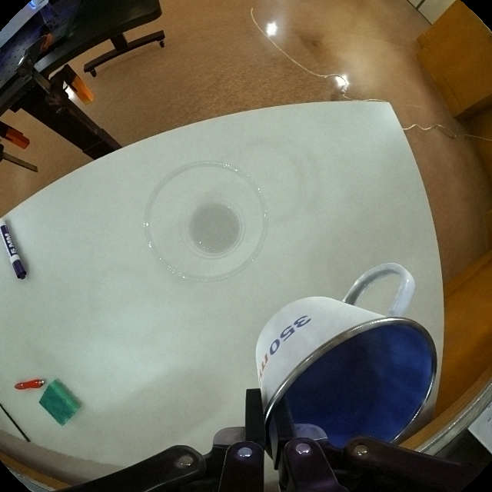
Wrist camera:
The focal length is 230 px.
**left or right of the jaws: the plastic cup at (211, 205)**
left

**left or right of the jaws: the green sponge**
left

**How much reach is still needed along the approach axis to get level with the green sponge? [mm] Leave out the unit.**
116

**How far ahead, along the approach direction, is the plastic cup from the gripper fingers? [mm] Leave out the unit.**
147

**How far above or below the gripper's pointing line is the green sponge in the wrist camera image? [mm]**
183 down

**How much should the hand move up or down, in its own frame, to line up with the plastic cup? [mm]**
127 up

